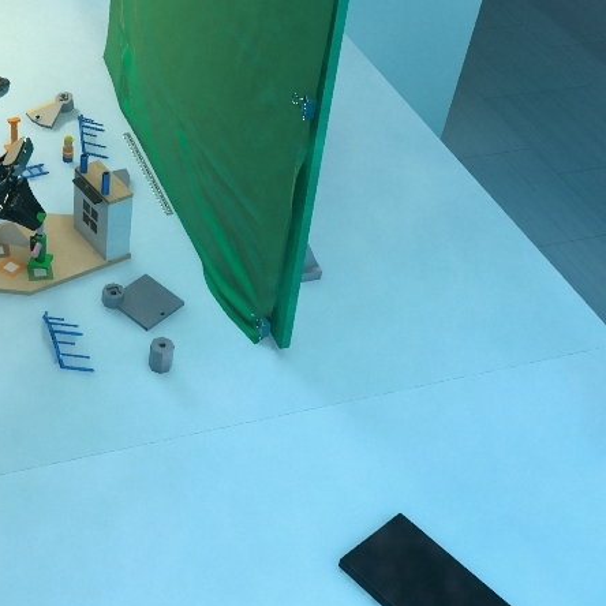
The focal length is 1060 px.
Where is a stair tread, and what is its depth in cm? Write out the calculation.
Position in the image: (42, 116)
Edge pixels: (34, 122), (73, 100)
Span in the image = sqrt((73 - 34)**2 + (122 - 100)**2) = 45 px
Real span ~ 10.5 cm
Depth = focal length * real span / span in the image = 1060 * 10.5 / 45 = 247.3 cm
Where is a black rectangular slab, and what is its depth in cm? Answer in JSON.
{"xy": [433, 593], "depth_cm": 152.5}
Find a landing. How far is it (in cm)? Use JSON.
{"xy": [137, 302], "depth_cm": 193.3}
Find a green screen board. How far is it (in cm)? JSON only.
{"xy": [224, 154], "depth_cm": 194.1}
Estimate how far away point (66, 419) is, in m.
1.734
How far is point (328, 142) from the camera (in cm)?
239.2
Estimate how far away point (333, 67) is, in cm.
151.8
